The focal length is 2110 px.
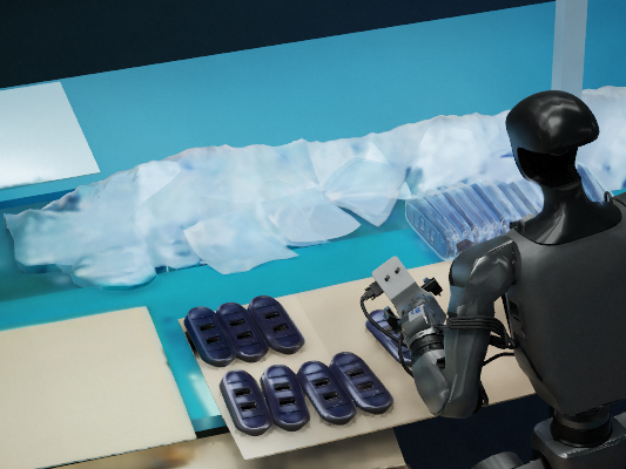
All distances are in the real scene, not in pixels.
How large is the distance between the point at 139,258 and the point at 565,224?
87.9 centimetres

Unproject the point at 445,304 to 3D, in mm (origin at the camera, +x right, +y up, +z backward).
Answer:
(221, -116, -3504)

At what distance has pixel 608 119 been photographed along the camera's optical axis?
3884 mm

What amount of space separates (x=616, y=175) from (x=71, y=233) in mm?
993

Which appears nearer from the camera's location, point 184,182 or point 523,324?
point 523,324

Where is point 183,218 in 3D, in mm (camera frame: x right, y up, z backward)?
(-225, 28, -3668)

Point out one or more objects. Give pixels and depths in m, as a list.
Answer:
- crumpled bag [210, 163]: 3.712 m
- plastic bag [234, 246]: 3.638 m

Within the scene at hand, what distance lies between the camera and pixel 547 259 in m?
3.014

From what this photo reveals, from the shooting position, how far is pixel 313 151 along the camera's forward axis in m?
3.843

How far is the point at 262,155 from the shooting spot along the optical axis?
3.762m

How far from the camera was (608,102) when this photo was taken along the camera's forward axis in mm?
3910

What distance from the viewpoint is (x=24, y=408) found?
3294mm

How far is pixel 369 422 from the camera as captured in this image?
324.1cm

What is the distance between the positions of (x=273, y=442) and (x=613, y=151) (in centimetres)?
100.5

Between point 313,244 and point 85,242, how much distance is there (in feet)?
1.299

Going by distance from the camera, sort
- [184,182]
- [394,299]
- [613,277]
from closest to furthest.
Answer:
[613,277]
[394,299]
[184,182]

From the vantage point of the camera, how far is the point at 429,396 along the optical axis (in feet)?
10.052

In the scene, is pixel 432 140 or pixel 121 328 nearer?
pixel 121 328
